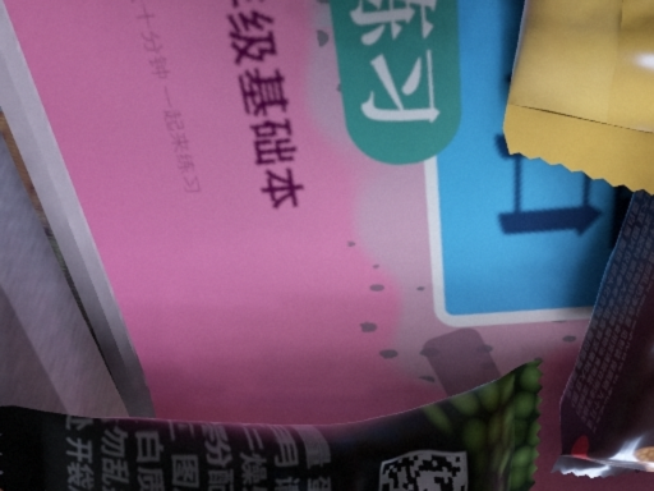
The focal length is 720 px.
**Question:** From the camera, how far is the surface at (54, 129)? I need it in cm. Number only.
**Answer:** 12.3

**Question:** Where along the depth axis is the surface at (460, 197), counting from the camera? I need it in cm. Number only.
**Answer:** 12.6

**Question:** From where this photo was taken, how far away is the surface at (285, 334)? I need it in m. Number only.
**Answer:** 0.146

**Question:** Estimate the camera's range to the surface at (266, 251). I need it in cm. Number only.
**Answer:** 13.4

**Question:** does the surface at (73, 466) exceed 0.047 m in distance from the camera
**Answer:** Yes

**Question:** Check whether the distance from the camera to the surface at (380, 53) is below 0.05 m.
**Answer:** No

